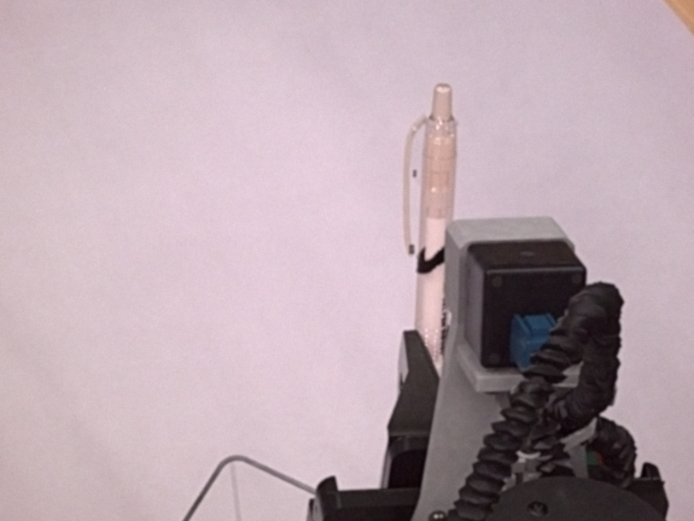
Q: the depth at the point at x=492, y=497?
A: 717 millimetres.
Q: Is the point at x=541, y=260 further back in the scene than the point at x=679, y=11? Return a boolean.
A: False
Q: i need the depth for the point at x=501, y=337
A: 817 millimetres.
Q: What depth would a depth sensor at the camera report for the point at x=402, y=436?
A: 877 millimetres.
